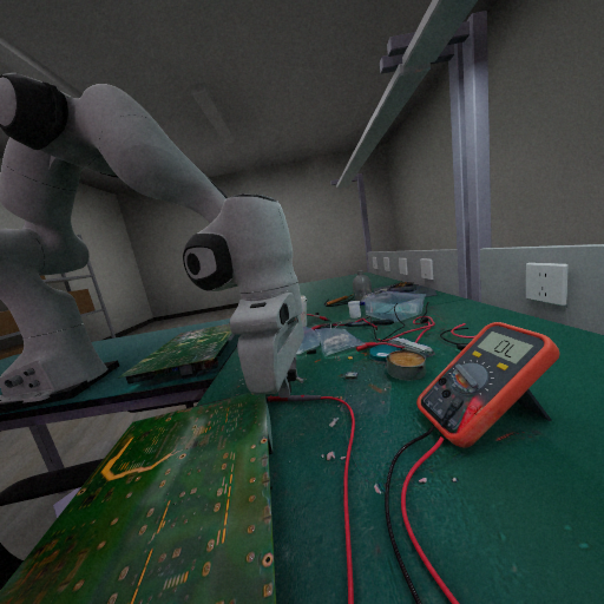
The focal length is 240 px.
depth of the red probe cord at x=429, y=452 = 9.7 inches
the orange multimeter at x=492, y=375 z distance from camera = 10.5 inches
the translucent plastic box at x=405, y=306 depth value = 27.8 inches
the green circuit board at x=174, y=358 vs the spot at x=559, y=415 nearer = The spot at x=559, y=415
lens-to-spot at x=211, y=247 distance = 12.8 inches
